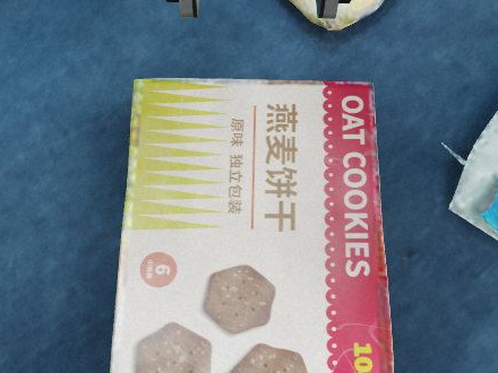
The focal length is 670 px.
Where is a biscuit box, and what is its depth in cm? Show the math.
Position in the image: (233, 252)
Edges: (118, 271), (387, 271)
Span in the image = 387 - 118 = 269 px
Actual span ~ 10.0 cm
Distance = focal length * actual span / span in the image = 670 * 10.0 / 269 = 24.9 cm
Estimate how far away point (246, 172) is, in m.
0.266
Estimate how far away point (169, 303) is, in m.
0.247
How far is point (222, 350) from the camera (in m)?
0.241
